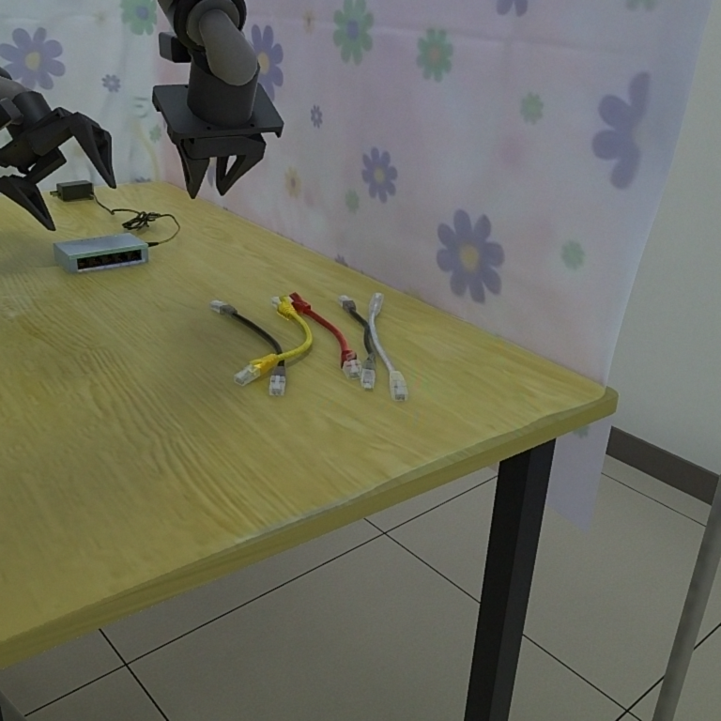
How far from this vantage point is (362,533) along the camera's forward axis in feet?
5.605

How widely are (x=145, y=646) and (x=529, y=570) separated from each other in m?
0.853

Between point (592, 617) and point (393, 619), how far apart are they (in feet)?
1.256

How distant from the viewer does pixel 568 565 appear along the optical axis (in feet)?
5.385

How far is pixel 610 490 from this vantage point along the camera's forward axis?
6.249 feet

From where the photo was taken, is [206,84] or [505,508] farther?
[505,508]

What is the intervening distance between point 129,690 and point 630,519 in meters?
1.132

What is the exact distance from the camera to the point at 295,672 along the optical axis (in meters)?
1.350

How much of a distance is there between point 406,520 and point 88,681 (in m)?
0.735

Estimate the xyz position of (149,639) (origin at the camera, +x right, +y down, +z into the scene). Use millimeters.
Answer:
(-376, 498, 1403)

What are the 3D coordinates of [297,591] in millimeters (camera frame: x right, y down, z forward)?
(-123, 451, 1533)

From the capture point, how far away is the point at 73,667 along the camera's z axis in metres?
1.338

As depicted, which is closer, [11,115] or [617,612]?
[11,115]

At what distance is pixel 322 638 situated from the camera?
1.424m

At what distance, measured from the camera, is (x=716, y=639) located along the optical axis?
1465 mm

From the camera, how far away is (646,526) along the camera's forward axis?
1.779 metres

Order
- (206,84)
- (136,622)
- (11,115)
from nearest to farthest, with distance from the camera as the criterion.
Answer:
(206,84), (11,115), (136,622)
